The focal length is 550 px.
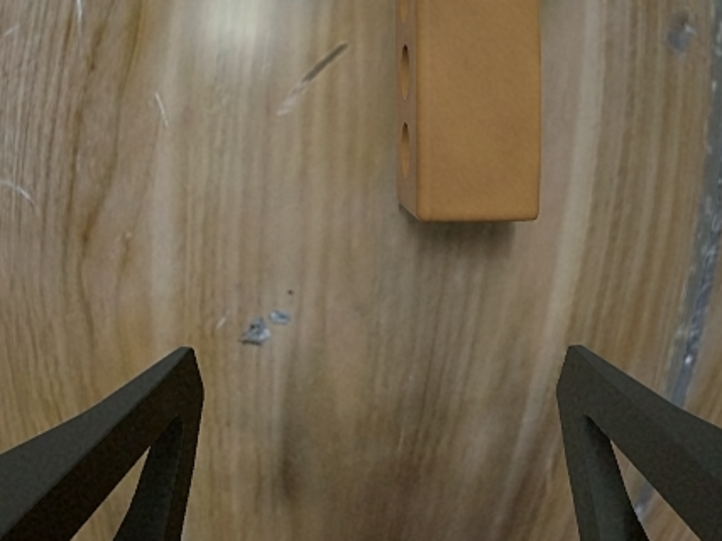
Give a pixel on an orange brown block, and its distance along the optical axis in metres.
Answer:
(442, 139), 0.162 metres

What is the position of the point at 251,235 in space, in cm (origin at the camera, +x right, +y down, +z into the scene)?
(-4.5, -1.4, 22.1)

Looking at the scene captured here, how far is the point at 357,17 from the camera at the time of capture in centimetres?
20.2

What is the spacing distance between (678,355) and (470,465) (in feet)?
0.401

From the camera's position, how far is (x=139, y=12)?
0.195 meters

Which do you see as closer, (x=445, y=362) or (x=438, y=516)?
(x=445, y=362)

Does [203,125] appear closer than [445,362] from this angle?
Yes

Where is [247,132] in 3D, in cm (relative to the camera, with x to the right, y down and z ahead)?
(-4.5, -5.5, 21.1)

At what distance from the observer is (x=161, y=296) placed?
225 millimetres

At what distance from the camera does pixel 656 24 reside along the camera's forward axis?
21.0cm

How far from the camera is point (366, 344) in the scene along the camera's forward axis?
0.775 feet

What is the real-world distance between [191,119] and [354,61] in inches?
2.74

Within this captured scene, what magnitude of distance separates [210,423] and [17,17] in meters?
0.205

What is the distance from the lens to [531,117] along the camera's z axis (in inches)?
6.39

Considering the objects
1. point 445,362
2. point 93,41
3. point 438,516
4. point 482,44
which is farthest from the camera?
point 438,516

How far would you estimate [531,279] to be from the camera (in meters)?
0.235

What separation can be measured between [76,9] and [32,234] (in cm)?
10.1

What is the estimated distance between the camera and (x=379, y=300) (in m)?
0.232
